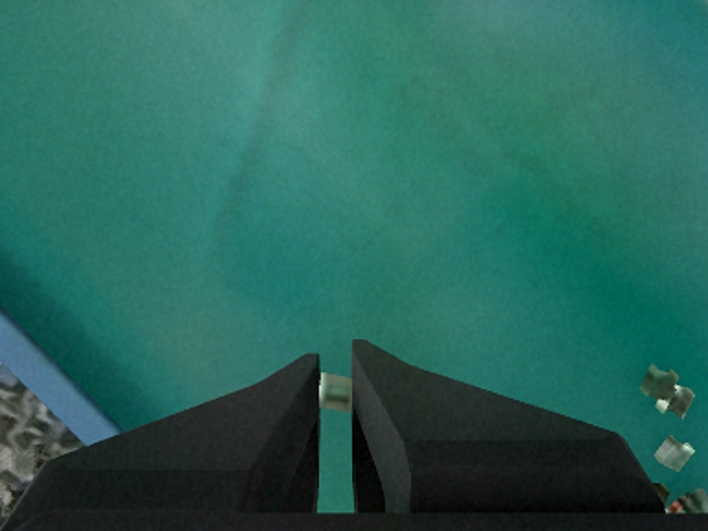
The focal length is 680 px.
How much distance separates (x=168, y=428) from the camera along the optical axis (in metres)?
0.069

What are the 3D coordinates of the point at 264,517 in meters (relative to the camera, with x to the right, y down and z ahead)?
(-0.007, 0.019, 0.051)

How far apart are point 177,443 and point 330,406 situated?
0.068 metres

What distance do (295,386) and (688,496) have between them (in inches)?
5.03

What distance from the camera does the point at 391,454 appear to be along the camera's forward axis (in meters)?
0.064

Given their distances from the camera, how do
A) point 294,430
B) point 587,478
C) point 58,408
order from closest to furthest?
point 587,478 → point 294,430 → point 58,408

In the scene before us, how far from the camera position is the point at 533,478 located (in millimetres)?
52

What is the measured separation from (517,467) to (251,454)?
0.076ft

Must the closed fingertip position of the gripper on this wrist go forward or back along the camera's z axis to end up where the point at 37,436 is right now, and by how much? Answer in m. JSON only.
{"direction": "forward", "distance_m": 0.029}

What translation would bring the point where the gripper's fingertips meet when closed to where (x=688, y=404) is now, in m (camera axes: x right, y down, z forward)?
(0.083, 0.012, 0.032)

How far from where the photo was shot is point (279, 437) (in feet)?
0.232

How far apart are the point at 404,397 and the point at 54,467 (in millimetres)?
35

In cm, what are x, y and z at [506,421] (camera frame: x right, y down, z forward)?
(1.4, 1.4, 6.2)

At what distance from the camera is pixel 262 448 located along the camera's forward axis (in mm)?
62

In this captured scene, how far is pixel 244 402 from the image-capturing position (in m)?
0.082

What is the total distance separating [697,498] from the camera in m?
0.170

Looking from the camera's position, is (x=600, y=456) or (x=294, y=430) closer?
(x=600, y=456)

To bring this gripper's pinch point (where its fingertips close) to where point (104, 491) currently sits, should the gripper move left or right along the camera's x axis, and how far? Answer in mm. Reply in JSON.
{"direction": "left", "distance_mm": 16}

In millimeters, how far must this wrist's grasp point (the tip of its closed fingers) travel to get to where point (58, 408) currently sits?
63

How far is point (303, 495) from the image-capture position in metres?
0.112

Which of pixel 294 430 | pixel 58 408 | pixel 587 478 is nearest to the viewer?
pixel 587 478

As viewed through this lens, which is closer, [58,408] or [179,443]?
[179,443]

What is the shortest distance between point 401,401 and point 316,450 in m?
0.052

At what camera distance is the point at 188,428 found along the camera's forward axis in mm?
70

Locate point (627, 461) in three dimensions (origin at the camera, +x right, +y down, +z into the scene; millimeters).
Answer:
(21, 15, 54)

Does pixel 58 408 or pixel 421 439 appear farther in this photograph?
pixel 58 408
